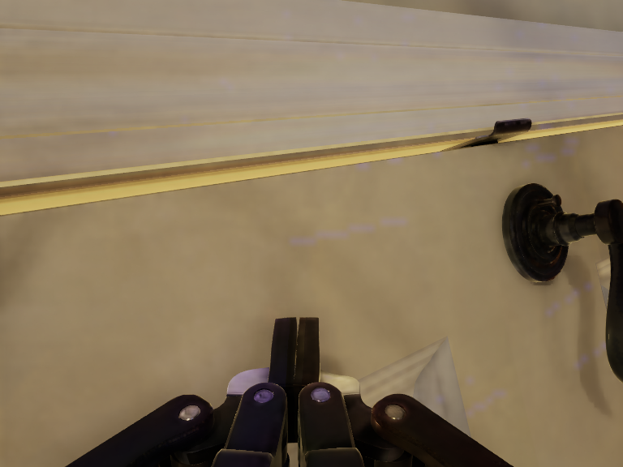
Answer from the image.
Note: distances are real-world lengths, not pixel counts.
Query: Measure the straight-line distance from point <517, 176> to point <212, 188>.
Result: 21.2cm.
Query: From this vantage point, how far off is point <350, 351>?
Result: 20.7cm.
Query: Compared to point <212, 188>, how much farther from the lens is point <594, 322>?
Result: 14.3cm.
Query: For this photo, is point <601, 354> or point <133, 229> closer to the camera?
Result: Point <133, 229>.
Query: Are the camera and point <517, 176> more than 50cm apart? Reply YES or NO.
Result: NO.
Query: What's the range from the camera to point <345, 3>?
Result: 20.6cm.
